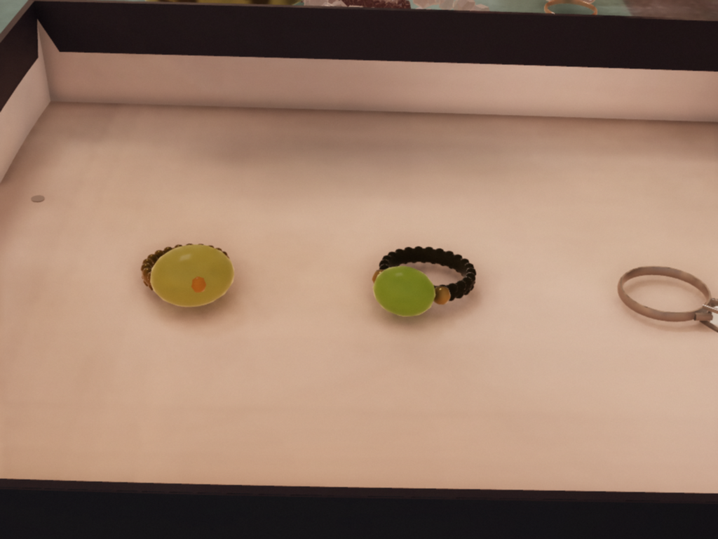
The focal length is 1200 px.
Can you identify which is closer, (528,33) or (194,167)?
(194,167)

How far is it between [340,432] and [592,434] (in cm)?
4.5

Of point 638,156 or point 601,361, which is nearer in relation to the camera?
point 601,361

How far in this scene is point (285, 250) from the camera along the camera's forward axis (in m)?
0.267

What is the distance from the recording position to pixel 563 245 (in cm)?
27.3

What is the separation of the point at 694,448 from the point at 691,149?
12.9cm

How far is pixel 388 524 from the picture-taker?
158 mm

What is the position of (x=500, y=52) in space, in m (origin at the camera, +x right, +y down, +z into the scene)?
(0.039, -0.059, 0.326)

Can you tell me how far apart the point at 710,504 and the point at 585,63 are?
0.192 m

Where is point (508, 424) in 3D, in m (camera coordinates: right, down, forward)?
(0.027, 0.028, 0.216)

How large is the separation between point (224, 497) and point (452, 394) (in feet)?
0.251

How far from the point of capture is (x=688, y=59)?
32.7cm

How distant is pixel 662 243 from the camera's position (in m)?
0.276

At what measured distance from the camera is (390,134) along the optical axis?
322 millimetres

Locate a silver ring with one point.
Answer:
(664, 316)

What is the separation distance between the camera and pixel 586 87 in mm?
331

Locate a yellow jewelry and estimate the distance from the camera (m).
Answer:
[184,274], 0.237 m

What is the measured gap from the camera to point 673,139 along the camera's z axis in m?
0.325

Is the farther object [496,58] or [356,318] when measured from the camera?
[496,58]
